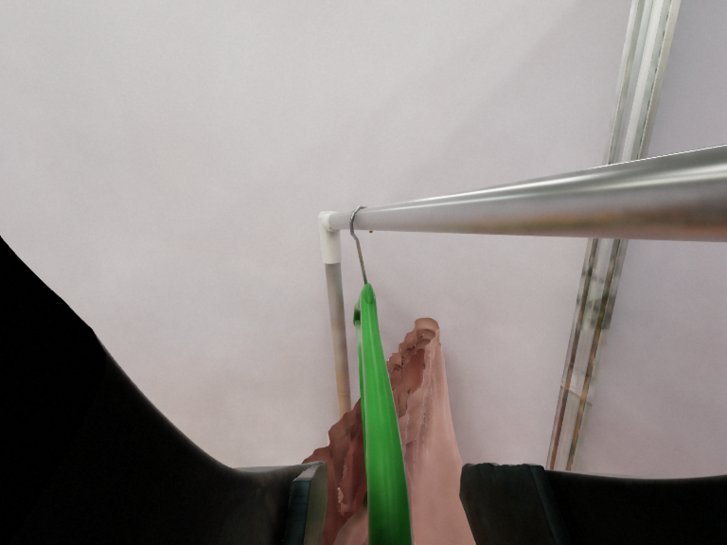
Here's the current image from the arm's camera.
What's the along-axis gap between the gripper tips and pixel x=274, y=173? Approx. 11.1 inches.
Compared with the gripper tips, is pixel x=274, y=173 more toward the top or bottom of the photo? Top.
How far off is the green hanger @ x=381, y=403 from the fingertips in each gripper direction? Left: 0.1 inches, then up: 0.3 inches, then forward: 0.6 inches.
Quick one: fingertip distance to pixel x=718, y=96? Approx. 17.6 inches.
